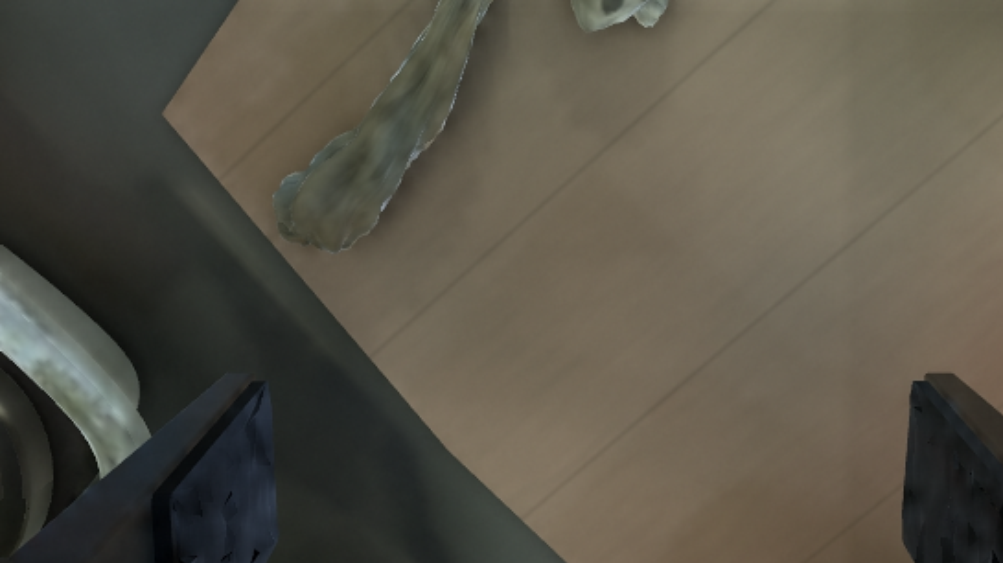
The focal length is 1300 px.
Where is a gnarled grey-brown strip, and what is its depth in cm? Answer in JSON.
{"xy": [368, 170], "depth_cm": 54.3}
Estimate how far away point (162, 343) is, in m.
0.609
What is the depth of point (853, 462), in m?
0.613
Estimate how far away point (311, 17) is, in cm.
57.5
